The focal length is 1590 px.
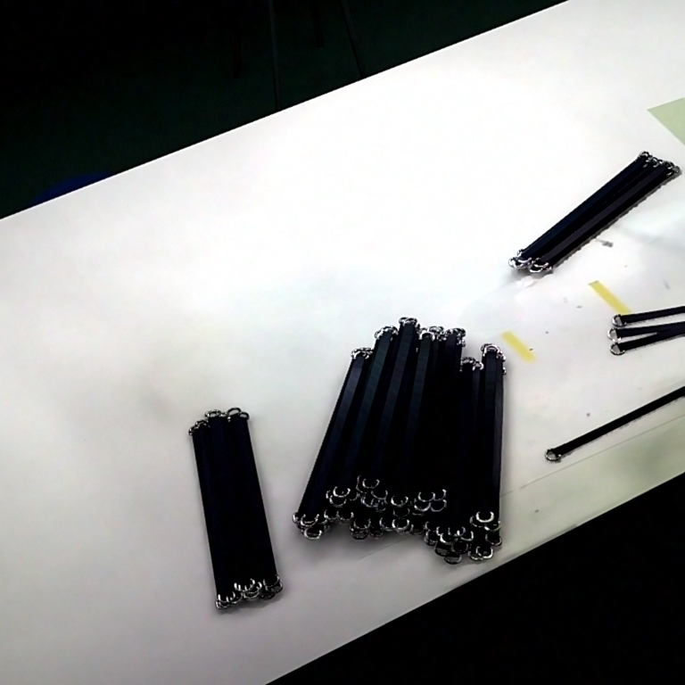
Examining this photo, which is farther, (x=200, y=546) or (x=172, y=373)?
(x=172, y=373)

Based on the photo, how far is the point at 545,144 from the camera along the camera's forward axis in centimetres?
293.4

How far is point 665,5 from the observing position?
10.691 ft

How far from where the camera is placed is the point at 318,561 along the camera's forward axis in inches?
88.02

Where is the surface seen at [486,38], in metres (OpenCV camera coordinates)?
(0.293, -0.618, 3.234)

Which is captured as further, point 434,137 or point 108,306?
point 434,137

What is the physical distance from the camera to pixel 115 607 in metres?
2.210

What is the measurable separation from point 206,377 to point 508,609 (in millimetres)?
879

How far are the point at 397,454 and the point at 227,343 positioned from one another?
0.424 meters

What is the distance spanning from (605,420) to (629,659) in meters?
0.751

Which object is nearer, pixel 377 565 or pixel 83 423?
pixel 377 565

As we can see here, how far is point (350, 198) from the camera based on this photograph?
2872mm

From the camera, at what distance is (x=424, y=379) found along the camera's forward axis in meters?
2.424

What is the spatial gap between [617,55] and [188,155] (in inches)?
34.18

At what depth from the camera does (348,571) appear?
2217 millimetres

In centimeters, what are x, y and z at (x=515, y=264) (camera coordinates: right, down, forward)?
(29.0, -13.1, 266.1)

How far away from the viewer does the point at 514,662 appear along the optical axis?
2976 mm
